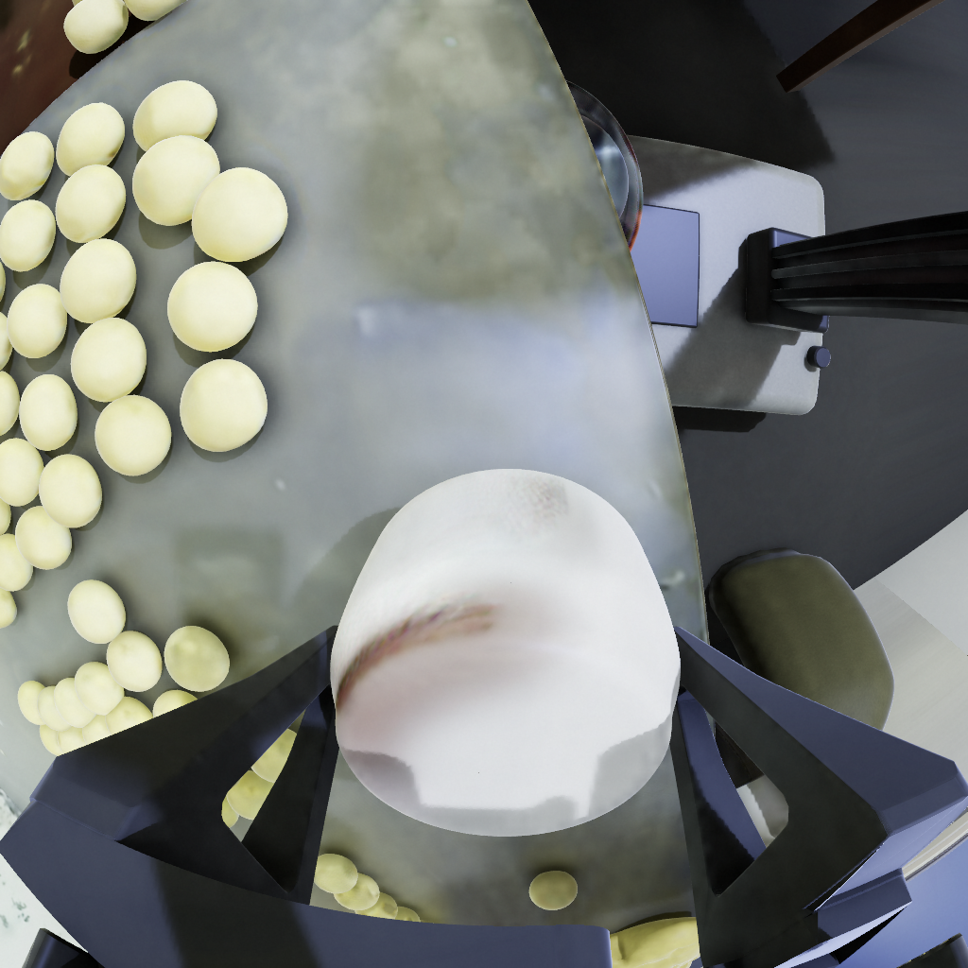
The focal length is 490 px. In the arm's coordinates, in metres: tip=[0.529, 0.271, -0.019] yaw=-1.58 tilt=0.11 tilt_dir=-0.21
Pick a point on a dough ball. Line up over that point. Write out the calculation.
Dough ball: at (119, 437)
Going straight down, the gripper lands at: (501, 531)
Error right in the image ≈ -0.141 m
Error up in the image ≈ 0.045 m
Image right, in the arm's axes = (cos(yaw), sin(yaw)) = (cos(-1.58), sin(-1.58)) = (-0.009, -1.000)
Image up, in the arm's axes = (-sin(yaw), cos(yaw)) = (1.000, -0.009)
Move = error right × image right + error up × image up = -0.141 × (-0.009, -1.000) + 0.045 × (1.000, -0.009) = (0.046, 0.141) m
Target = tip + move = (0.529, 0.271) + (0.046, 0.141) = (0.575, 0.412) m
Length of the move = √(0.046² + 0.141²) = 0.148 m
Lined up before the move (within 0.02 m)? 0.148 ≥ 0.02, so no
